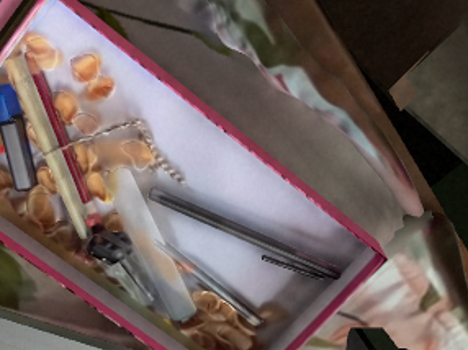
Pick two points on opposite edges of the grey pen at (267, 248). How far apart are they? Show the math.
Actual size ≈ 15.0 cm
Edge pixels: (147, 196), (337, 279)
Size in pixels = sqrt((337 - 147)^2 + (279 - 196)^2) = 207 px
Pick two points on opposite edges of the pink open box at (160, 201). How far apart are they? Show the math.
Actual size ≈ 15.9 cm
Edge pixels: (87, 304), (222, 116)
Size in pixels = sqrt((222 - 87)^2 + (304 - 116)^2) = 231 px
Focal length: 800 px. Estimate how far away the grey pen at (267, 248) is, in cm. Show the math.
Distance = focal length * actual size / size in pixels = 800 * 15.0 / 207 = 58.0 cm
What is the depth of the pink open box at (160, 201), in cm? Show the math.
Distance = focal length * actual size / size in pixels = 800 * 15.9 / 231 = 55.1 cm
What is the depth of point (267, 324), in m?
0.598
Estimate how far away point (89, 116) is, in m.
0.534
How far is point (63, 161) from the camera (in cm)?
55.0
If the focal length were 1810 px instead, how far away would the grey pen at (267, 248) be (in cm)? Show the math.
Distance = focal length * actual size / size in pixels = 1810 * 15.0 / 207 = 131.2 cm
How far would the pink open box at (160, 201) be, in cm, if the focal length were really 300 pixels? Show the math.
Distance = focal length * actual size / size in pixels = 300 * 15.9 / 231 = 20.6 cm
